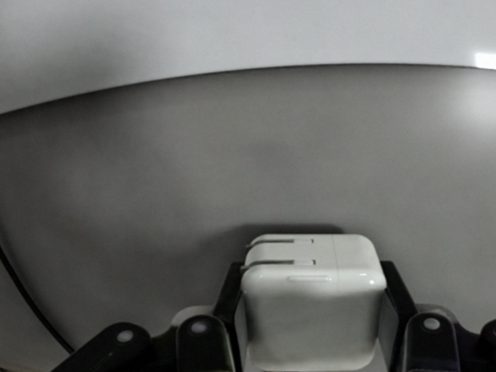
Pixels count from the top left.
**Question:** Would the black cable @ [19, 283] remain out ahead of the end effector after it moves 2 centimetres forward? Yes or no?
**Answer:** No

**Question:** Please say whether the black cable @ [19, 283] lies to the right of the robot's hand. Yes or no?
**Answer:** No

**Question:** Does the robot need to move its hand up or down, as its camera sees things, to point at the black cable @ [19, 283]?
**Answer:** down

